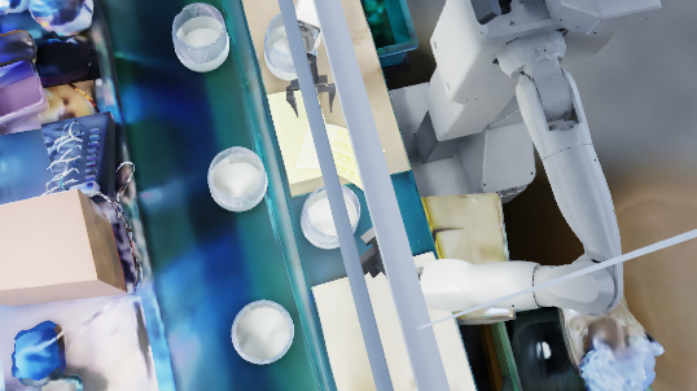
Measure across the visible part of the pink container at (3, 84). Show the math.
Actual span ≈ 16.6 cm
Edges: (2, 67), (21, 121)
Apparent span = √((21 − 2)² + (121 − 67)²) = 57 px
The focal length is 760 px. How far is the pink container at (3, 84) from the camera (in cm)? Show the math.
Depth = focal length × actual span / apparent span = 760 × 16.6 / 57 = 221.3 cm
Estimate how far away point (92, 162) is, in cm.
213.3
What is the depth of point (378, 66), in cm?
240.2
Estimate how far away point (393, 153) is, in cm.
231.0
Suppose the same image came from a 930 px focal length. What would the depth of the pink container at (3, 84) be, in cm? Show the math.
Depth = focal length × actual span / apparent span = 930 × 16.6 / 57 = 270.8 cm
